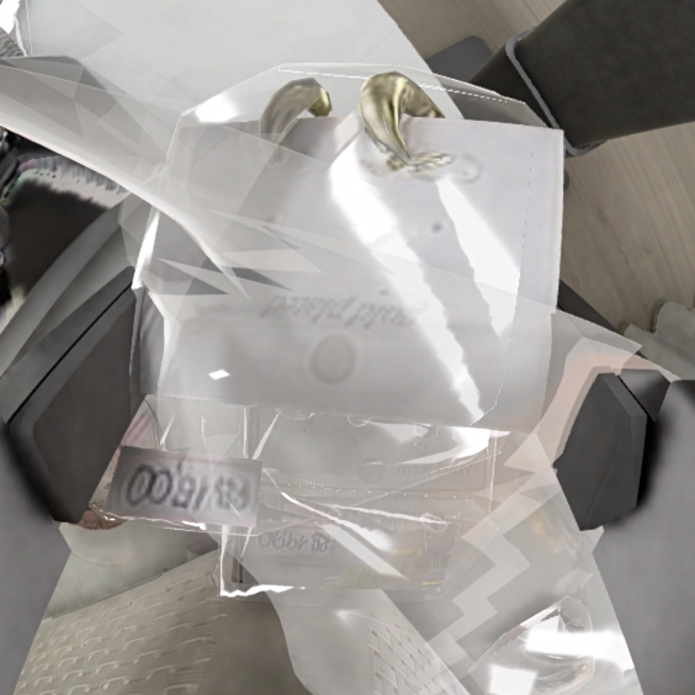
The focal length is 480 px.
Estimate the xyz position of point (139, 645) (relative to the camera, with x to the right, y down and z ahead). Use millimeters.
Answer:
(-63, 90, 118)

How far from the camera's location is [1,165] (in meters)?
0.073

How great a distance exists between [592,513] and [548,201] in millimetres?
39

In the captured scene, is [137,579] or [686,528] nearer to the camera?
[686,528]

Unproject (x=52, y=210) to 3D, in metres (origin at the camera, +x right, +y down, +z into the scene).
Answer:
(-0.066, -0.032, 0.091)

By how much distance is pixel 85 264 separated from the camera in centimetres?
12.9

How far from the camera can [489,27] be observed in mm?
1079

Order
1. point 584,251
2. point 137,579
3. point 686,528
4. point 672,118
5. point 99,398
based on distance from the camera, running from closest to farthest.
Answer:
point 686,528, point 99,398, point 137,579, point 672,118, point 584,251

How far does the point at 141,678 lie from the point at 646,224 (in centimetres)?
153.7

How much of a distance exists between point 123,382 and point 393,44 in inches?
4.51

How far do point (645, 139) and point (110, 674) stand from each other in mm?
1585

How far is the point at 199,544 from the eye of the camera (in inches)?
6.24

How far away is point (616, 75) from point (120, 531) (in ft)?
1.558

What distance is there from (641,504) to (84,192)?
117mm

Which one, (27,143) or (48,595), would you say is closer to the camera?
(48,595)

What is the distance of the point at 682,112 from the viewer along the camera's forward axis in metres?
0.284

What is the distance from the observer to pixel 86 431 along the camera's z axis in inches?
1.94

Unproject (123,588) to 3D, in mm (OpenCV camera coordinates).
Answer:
(-91, 98, 165)

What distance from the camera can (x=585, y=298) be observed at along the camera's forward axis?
128.0 centimetres

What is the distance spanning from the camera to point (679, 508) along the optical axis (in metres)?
0.033

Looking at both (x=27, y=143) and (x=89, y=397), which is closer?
(x=89, y=397)

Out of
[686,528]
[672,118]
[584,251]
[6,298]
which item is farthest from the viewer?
[584,251]

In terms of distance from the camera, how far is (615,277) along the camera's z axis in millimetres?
1264
